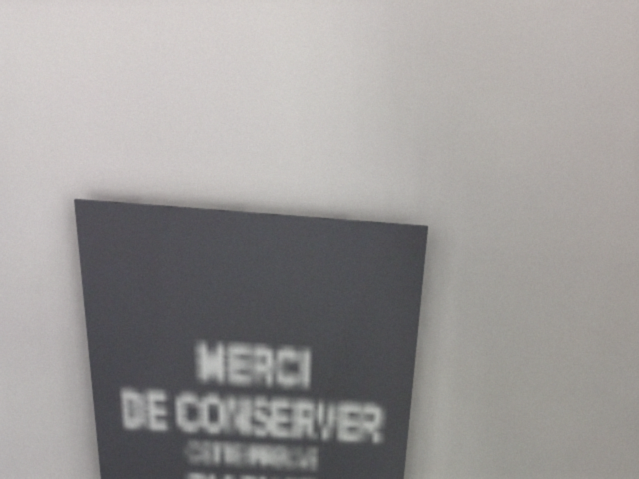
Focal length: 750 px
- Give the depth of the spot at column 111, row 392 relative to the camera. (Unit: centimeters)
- approx. 8.8 centimeters
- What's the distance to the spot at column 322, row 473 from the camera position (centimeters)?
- approx. 9.3 centimeters
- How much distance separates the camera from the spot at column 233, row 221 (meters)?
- approx. 0.080 meters
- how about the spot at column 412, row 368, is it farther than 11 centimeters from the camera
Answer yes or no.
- no
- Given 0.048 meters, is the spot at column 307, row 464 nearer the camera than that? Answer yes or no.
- no
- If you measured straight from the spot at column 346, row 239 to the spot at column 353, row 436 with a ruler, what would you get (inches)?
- approx. 1.0 inches
